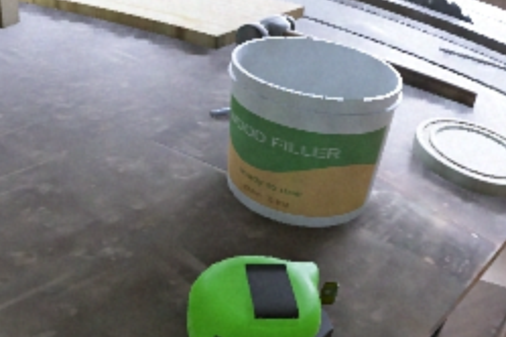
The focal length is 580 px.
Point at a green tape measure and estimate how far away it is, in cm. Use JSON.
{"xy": [271, 305], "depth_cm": 24.9}
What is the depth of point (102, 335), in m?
0.28
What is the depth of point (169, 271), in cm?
32.1
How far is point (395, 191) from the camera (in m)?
0.39
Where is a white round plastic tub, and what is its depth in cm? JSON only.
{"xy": [283, 126], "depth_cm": 31.8}
